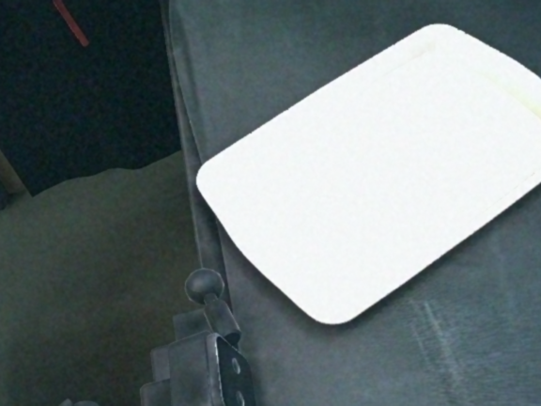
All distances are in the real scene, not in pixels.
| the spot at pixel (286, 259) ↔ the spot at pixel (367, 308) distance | 57 millimeters. |
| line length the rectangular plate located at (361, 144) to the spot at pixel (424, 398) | 175 millimeters. |
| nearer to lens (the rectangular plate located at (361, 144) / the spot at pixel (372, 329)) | The spot at pixel (372, 329). |
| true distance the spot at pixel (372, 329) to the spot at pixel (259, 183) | 124 millimeters. |
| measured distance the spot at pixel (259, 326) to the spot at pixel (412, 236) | 105 millimeters. |
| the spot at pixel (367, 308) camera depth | 442 millimeters. |
